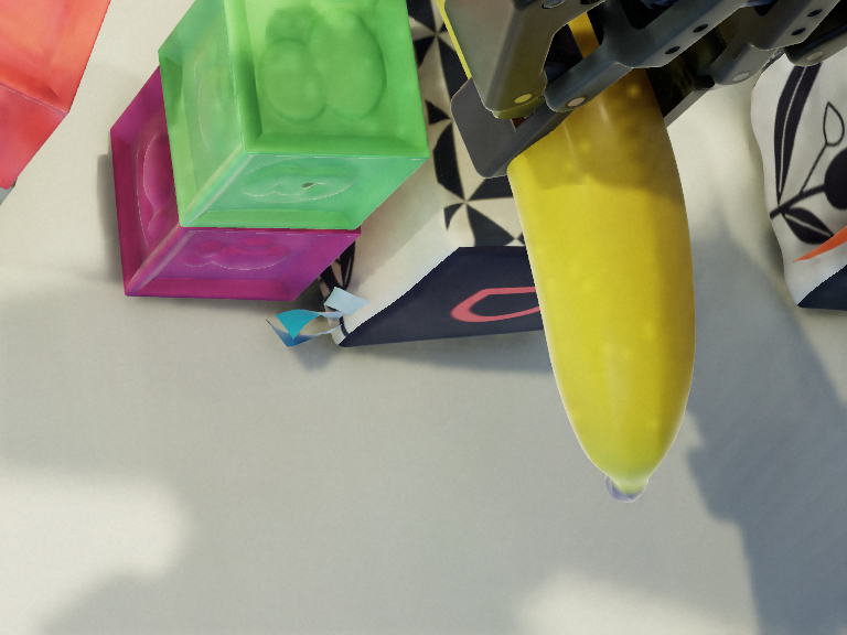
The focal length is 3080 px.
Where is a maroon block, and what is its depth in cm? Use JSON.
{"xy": [208, 259], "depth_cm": 87.9}
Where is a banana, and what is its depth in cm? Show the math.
Position in the image: (636, 222)
Edge pixels: (539, 306), (693, 271)
Span in pixels = √((693 − 539)² + (306 − 271)²) = 158 px
Real span ≈ 3.7 cm
Distance = focal length × real span / span in pixels = 3080 × 3.7 / 158 = 72.1 cm
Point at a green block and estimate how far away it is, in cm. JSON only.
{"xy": [234, 75], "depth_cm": 80.8}
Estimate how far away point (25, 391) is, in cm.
87.0
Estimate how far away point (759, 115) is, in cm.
99.5
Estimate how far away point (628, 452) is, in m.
0.71
